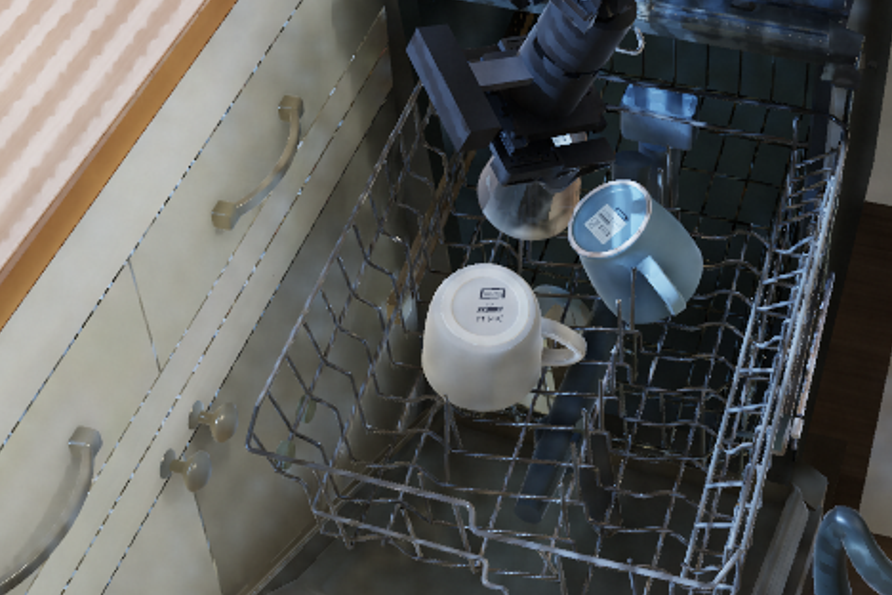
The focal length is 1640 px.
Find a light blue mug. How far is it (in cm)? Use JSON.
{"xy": [620, 243], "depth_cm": 129.5}
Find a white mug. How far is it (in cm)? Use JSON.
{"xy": [467, 311], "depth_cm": 128.4}
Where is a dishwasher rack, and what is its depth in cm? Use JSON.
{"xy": [643, 111], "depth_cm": 138.5}
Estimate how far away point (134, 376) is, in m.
1.172
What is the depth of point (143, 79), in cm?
111.5
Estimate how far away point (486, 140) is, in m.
1.127
